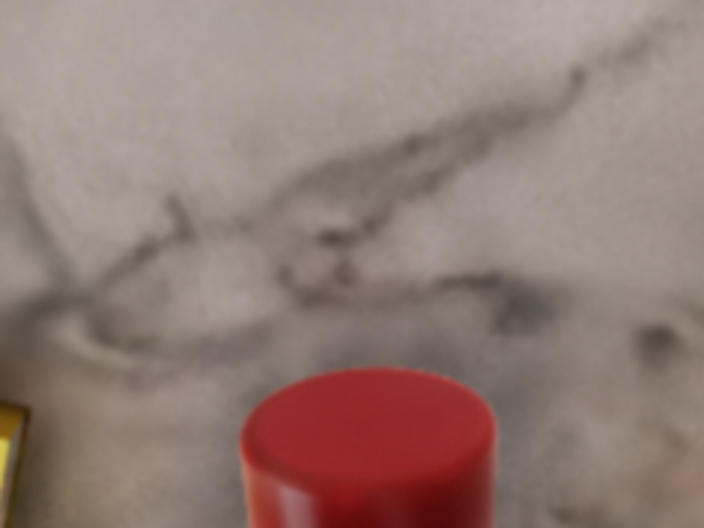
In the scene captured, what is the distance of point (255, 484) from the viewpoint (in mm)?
73

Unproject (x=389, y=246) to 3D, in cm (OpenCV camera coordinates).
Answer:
(0.4, -0.2, 9.8)

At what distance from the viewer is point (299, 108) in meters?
0.094

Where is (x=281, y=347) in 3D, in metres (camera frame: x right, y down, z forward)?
(-0.008, 0.010, 0.102)

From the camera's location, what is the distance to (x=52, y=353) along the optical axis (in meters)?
0.101

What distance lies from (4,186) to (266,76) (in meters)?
0.030

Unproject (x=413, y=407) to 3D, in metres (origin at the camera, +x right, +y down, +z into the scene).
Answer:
(0.006, 0.013, 0.079)

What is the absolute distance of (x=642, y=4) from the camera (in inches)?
3.60

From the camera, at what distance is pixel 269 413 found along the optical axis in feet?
0.262

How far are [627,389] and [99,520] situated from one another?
68 mm

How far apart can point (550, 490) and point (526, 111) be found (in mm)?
48

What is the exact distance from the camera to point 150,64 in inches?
3.63

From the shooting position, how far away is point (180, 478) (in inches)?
4.21

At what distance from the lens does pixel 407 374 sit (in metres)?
0.086

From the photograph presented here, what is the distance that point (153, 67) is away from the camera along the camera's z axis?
0.092 meters
